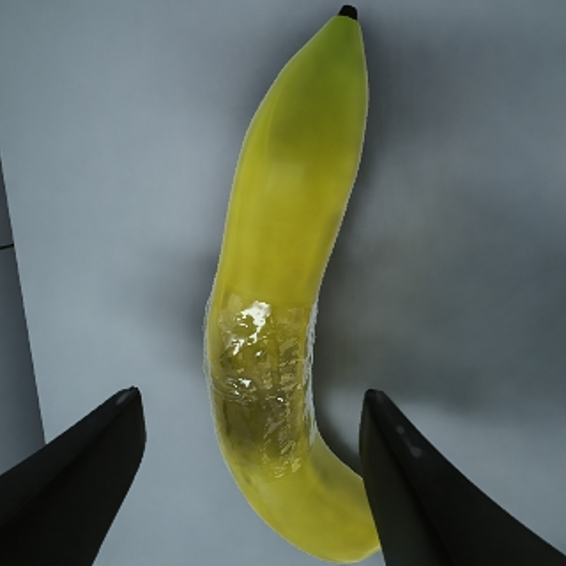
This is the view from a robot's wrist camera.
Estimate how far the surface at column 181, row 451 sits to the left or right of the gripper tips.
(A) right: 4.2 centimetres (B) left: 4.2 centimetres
B
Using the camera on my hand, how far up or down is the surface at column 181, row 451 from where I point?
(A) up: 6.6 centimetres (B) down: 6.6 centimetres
B
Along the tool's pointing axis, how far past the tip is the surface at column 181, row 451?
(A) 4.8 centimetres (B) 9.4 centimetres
A
